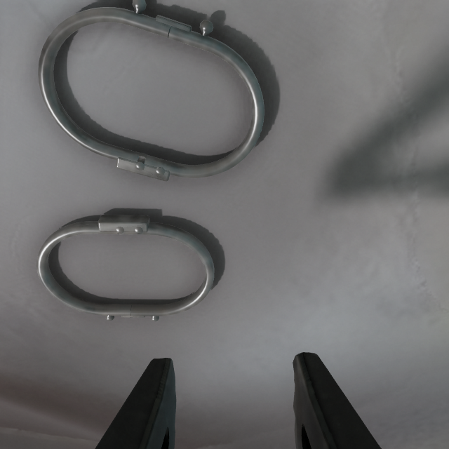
Only counting the approach direction, point 337,356 is forward of the fingertip plane by 5.1 cm.
Projected onto the approach axis, the distance from the fingertips to point 69,357 comes to 4.9 cm.
To be in line with point 337,356, the fingertips should slide 4.6 cm to the right.
The TCP must translate sideways to align with point 131,276, by 3.6 cm to the left.
The sideways correction needed to align the end effector with point 69,357 is 6.7 cm to the left.
